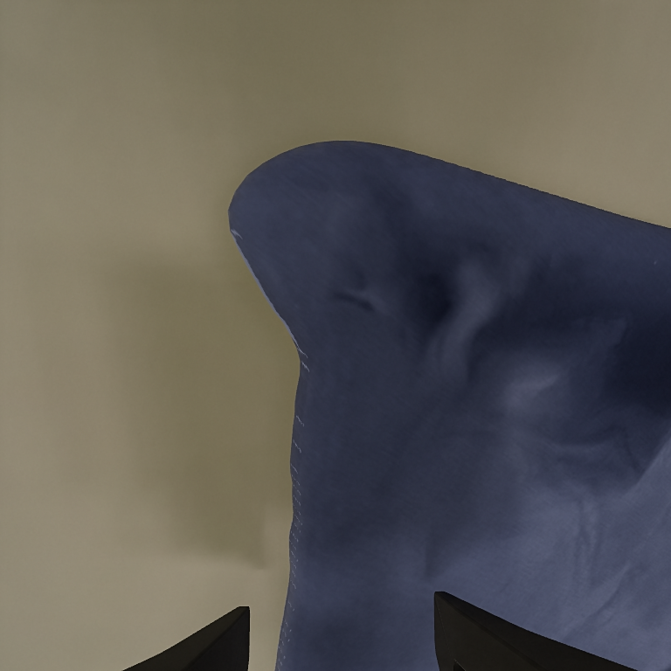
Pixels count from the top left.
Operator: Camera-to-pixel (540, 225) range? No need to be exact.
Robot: 0.08 m
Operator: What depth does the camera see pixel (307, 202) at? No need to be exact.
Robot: 0.07 m
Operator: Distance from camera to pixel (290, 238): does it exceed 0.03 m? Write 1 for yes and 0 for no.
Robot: 1
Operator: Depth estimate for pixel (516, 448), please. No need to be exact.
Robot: 0.10 m
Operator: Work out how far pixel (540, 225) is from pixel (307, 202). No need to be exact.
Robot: 0.05 m
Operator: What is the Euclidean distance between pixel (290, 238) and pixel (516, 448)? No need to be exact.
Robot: 0.08 m
